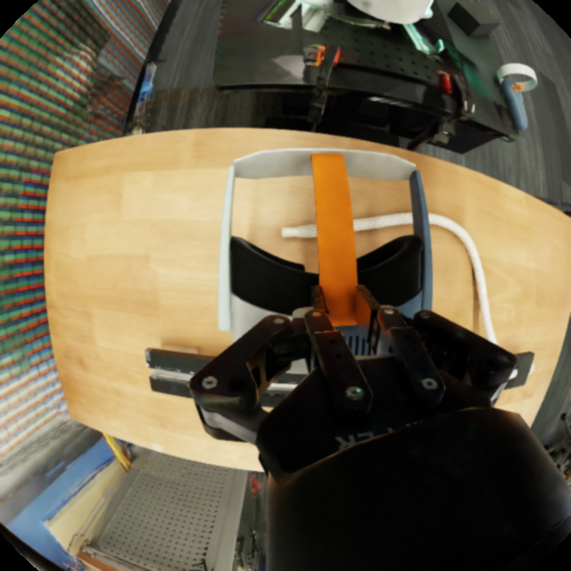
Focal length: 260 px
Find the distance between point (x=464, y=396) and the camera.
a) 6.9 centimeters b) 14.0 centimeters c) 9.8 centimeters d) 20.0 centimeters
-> a
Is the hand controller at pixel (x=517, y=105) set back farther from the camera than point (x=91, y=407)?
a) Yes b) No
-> b
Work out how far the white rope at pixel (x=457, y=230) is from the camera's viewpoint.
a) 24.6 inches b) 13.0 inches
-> b
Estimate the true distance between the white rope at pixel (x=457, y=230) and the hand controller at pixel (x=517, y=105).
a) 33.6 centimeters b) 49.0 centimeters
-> a
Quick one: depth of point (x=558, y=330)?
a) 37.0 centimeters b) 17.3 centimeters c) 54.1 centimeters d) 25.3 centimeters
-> a
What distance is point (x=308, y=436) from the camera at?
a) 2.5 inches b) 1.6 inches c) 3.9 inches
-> a
